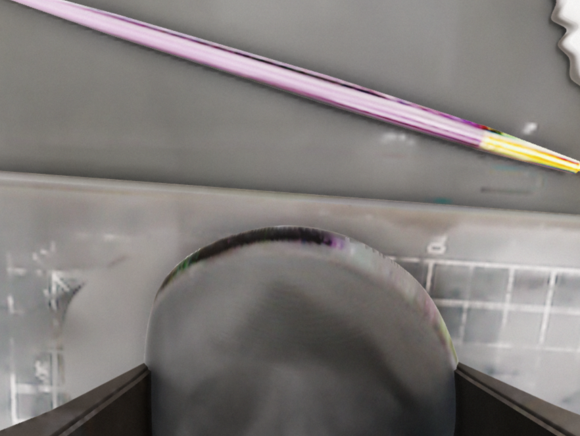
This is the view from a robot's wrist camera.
Projected onto the approach axis, the distance from the fingertips to the purple paintbrush at pixel (462,135) comes to 39mm.
